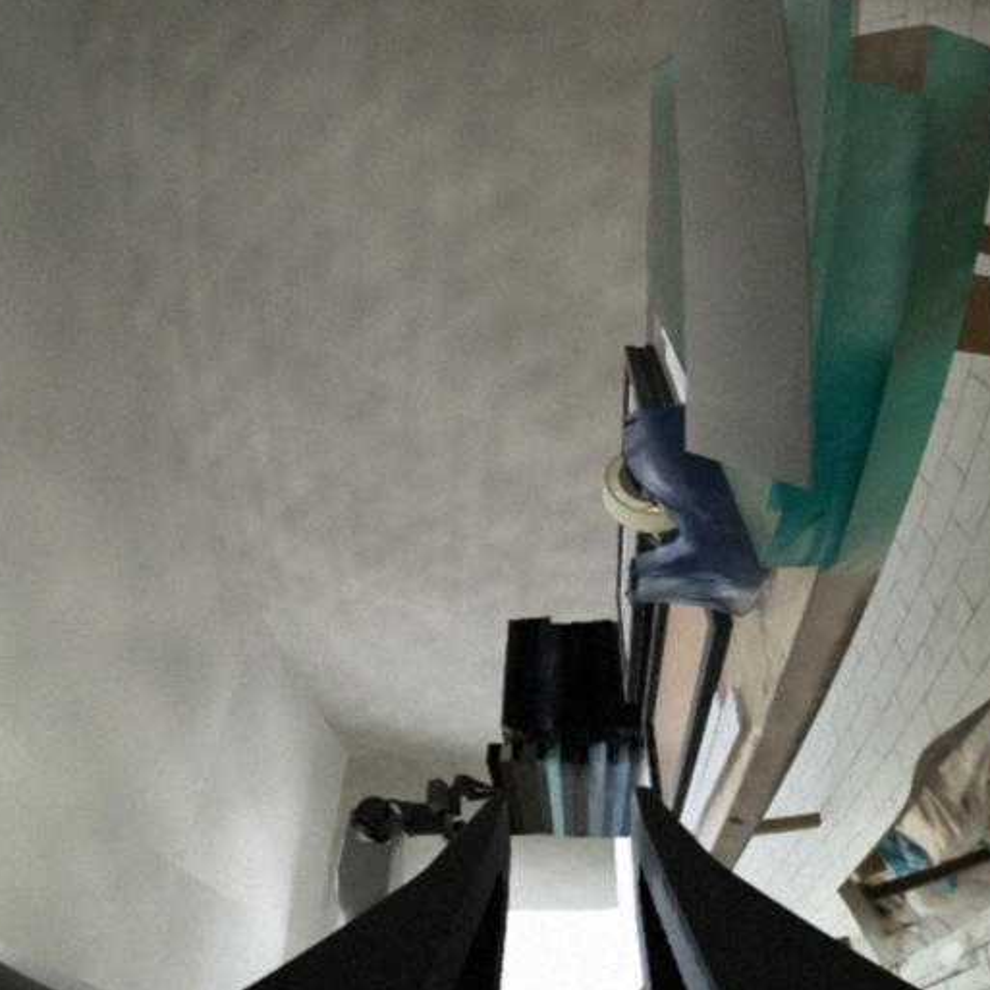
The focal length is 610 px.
Input: How far would the fingers have to move in a straight line to touch the spot at (796, 74), in cm? Number only.
Output: 28.2
Input: Before grasping the spot at (896, 211), what lateral and vertical alignment move is needed, in cm?
Output: right 14.0; up 15.4
Input: Which way in the onboard image, up or down, gets the tool pointing at the spot at (828, 454)?
Output: up
Input: From the jaws, how far left or right is the spot at (828, 454), in cm?
Output: right 13.0
Input: How far should I advance the hand so its fingertips are level with the spot at (828, 454), in cm? Number only.
Output: 20.0
Input: How far in front of the end effector tip, along its axis, is the spot at (896, 211), in cm? Number only.
Output: 15.5
